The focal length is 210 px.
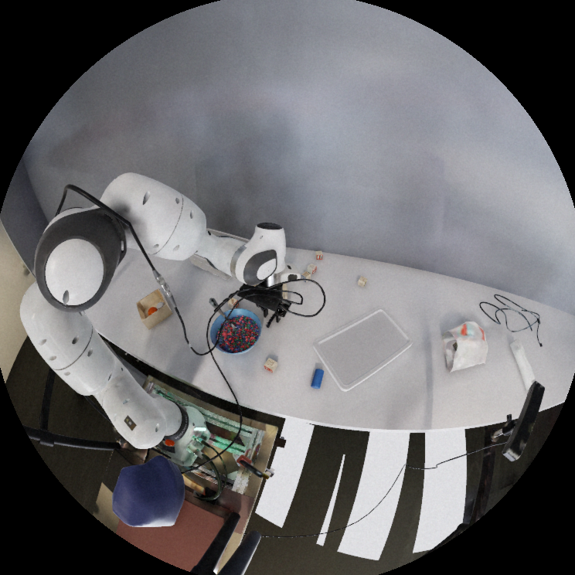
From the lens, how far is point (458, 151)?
0.467 m

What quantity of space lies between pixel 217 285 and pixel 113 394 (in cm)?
66.5

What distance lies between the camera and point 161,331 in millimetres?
718

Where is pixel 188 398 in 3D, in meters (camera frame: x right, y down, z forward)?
(-0.381, 0.426, 0.650)

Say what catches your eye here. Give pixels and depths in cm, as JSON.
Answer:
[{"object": "white strip", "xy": [514, 344], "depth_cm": 50.9}, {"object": "white bag", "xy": [456, 343], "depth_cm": 55.9}, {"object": "translucent container lid", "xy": [356, 348], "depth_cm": 65.0}, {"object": "open box", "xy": [149, 299], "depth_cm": 78.6}]

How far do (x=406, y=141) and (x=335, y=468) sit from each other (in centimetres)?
193.5

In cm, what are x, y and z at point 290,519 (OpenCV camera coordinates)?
(1.7, 163.8, 77.3)

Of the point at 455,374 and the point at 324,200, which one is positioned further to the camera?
the point at 324,200

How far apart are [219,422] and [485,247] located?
1402 mm

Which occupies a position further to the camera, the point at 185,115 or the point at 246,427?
the point at 185,115

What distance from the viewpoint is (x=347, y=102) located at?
49.5 cm

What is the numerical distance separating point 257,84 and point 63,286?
2.824ft

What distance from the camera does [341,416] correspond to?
50.0 centimetres

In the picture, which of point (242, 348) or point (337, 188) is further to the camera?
point (337, 188)

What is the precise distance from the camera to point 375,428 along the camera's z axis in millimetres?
462

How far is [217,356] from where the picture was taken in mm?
649

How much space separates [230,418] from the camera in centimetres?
60.7

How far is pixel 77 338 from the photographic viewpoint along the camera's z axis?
0.558ft
